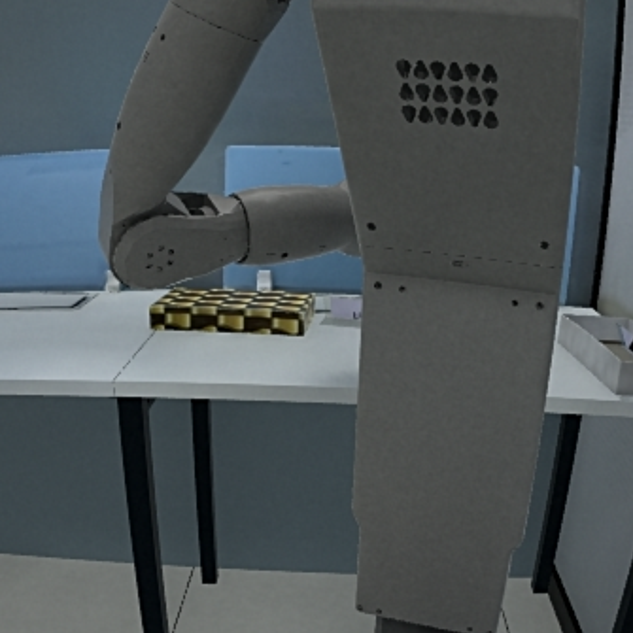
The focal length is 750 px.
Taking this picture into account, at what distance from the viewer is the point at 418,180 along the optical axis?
593 millimetres

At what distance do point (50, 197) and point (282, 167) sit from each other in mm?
517

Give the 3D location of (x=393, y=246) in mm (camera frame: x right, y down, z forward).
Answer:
(68, -63, 663)

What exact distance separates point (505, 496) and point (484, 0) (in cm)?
46.6

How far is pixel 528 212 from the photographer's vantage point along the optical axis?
1.913 ft

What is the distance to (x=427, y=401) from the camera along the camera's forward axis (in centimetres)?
71.2

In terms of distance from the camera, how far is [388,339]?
710mm

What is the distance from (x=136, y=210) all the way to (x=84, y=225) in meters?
0.831

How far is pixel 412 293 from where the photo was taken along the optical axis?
2.270 ft

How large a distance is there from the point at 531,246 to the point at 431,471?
0.253 meters

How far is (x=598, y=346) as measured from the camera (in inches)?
45.49

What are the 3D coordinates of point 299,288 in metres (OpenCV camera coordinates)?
(-0.037, -0.062, 1.624)

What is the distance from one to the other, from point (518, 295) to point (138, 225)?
0.441 m

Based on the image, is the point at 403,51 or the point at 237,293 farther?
the point at 237,293

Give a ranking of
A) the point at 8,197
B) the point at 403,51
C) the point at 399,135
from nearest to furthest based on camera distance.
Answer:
1. the point at 403,51
2. the point at 399,135
3. the point at 8,197

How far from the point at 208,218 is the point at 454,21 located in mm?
487

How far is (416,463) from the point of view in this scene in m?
0.731

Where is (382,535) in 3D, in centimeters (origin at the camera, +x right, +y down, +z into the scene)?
(7.0, 23.0, 76.3)

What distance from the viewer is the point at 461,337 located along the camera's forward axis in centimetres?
68.6

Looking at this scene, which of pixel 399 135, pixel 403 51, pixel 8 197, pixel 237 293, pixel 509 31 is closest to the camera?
pixel 509 31

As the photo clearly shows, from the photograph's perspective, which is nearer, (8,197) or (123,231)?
(123,231)

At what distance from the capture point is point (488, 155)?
55.1 cm

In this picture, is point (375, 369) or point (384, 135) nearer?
point (384, 135)
